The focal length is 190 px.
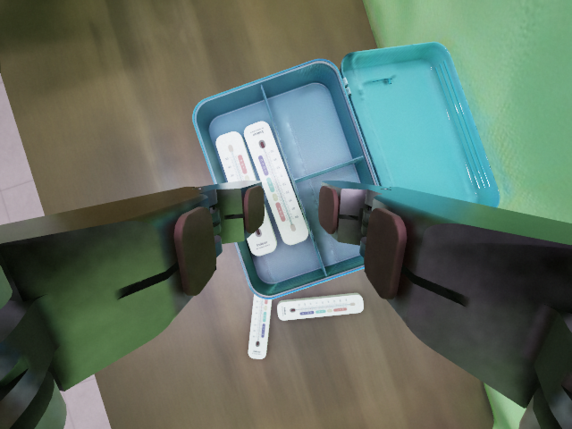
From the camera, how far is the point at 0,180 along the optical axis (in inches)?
43.03

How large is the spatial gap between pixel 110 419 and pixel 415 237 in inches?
22.14

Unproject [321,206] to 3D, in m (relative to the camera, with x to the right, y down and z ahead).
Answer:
(0.025, -0.006, 0.136)

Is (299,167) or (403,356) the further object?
(403,356)

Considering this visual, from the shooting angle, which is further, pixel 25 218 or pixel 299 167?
pixel 25 218

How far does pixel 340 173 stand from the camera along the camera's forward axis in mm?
218

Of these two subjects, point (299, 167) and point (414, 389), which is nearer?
point (299, 167)

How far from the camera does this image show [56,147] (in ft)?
1.084

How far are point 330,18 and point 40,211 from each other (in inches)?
67.42

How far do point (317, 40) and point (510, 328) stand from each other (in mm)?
430

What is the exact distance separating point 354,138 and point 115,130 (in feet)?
1.306

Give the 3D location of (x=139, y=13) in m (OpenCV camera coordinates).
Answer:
(-0.256, -0.351, 0.328)

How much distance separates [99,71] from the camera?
1.080 feet

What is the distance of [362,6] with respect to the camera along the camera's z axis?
321 millimetres

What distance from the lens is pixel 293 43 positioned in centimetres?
32.3

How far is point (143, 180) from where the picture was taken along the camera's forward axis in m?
0.327

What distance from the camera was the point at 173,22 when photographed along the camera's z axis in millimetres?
327
